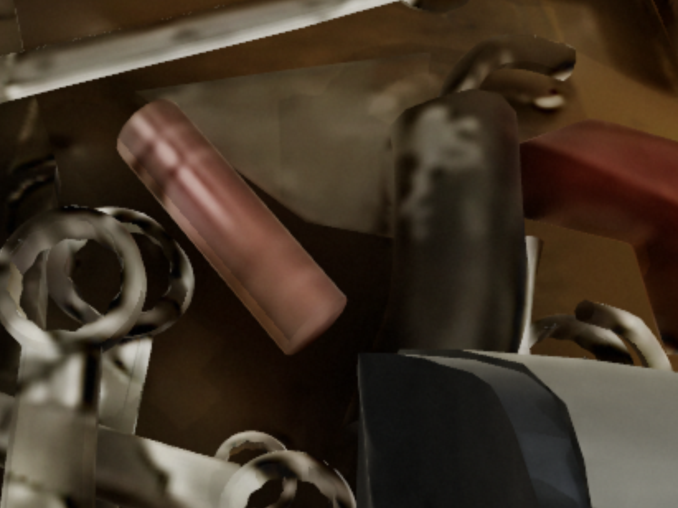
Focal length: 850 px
Tell me: the point at (553, 71) or the point at (207, 220), which is nearer the camera? -> point at (207, 220)
How far apart are the pink cylinder at (211, 213) and the point at (470, 309) in real space, point to point (millimeters)? -> 58
distance from camera to the pink cylinder at (211, 213) (millimeters)? -> 188
For the point at (672, 208) and the point at (470, 309), which is farther from the camera? -> point at (672, 208)
which one is more distant the point at (426, 192) or the point at (340, 14) -> point at (340, 14)
